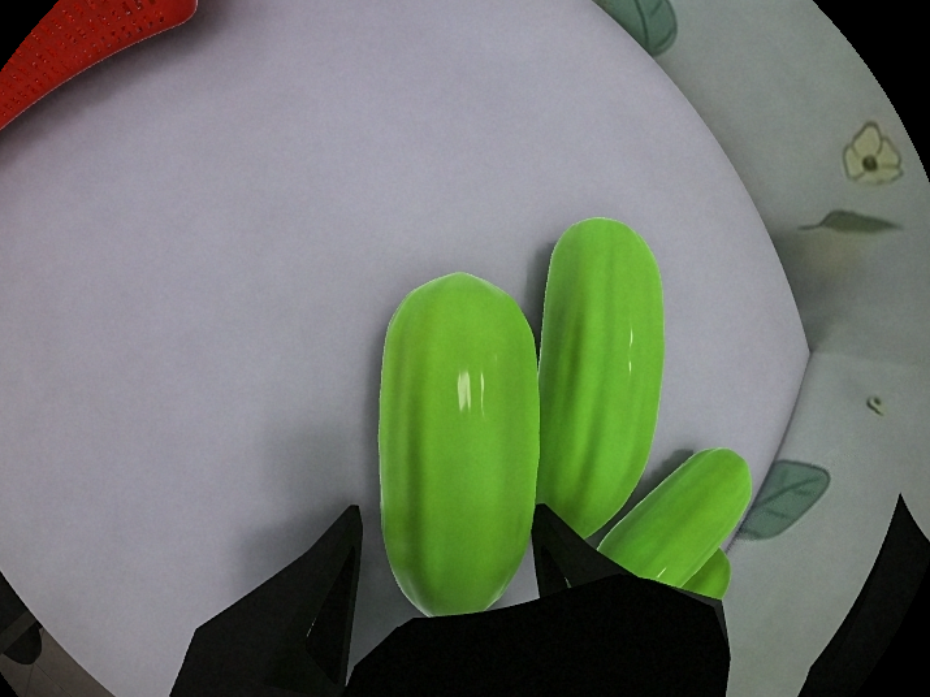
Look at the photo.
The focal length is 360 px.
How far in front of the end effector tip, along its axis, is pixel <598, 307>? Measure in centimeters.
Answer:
It's 2.0 cm.
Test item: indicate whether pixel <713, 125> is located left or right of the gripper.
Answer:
Right, judging by the image.
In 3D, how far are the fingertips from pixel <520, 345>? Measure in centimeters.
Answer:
roughly 6.7 cm
